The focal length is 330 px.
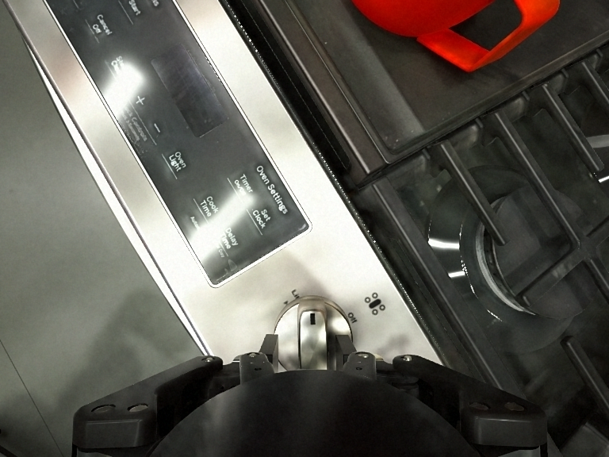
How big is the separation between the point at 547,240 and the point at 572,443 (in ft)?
0.484

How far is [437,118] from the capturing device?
0.243 metres

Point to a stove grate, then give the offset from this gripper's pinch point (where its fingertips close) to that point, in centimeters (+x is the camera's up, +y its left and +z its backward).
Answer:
[385, 213], offset (7.9, -5.1, -2.4)

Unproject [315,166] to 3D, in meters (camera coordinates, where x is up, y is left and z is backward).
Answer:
(0.043, -0.007, -0.230)

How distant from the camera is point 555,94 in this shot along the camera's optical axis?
10.57 inches

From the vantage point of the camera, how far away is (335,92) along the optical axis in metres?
0.220

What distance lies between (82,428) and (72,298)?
3.642 ft

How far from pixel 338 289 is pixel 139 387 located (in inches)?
5.48

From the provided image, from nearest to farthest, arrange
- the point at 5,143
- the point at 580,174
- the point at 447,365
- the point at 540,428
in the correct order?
the point at 540,428
the point at 447,365
the point at 580,174
the point at 5,143

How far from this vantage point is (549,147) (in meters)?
0.353

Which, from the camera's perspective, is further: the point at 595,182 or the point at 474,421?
the point at 595,182

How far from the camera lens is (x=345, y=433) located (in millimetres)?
41

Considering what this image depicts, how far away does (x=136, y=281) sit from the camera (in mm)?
1045

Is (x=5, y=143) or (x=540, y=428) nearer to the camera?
(x=540, y=428)

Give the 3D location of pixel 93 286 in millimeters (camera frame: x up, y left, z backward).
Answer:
(-174, 640, -1014)

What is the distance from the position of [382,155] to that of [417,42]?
0.339 feet

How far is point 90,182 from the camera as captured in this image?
1070mm

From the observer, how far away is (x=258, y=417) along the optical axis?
4.6 centimetres
